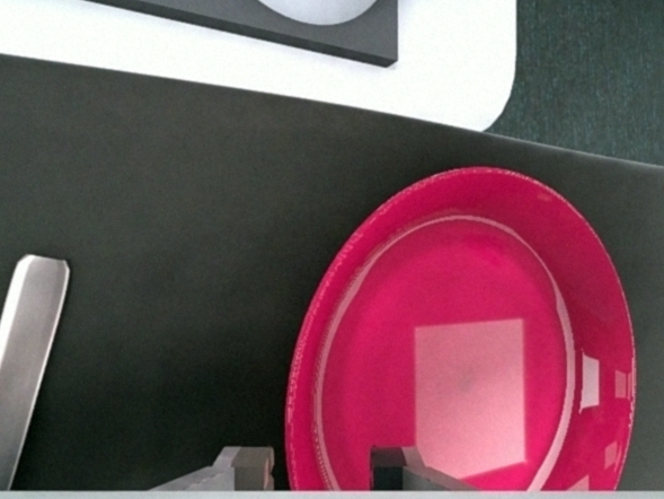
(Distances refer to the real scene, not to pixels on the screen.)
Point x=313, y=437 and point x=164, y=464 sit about 52 mm from each other.
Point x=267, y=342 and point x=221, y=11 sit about 228 mm from each other.
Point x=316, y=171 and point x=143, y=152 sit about 62 mm from each other.
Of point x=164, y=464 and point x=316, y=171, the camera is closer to point x=164, y=464.
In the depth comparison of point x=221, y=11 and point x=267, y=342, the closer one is point x=267, y=342.
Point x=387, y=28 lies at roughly 354 mm from the camera.
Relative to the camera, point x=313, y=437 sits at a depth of 175 mm.
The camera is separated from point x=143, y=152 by 156 mm.
